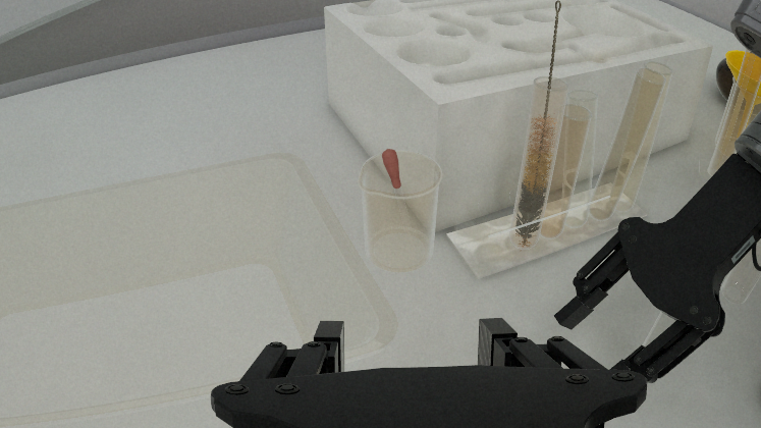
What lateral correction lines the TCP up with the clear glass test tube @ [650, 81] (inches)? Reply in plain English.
9.4 in right, roughly.
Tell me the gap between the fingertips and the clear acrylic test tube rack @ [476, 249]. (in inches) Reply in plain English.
Something like 12.6 in.
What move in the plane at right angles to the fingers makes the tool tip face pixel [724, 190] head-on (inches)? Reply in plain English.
You'd go 7.4 in right and 1.9 in up.
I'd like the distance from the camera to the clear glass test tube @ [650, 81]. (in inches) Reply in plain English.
About 17.1 in.
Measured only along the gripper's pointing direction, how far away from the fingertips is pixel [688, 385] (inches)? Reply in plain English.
8.2 in in the pointing direction.
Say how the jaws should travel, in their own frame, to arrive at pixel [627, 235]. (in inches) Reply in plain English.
Estimate: 5.5 in right, 0.8 in up and 5.0 in forward.
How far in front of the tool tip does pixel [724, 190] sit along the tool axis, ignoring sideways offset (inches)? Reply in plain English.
About 3.5 in, forward only.
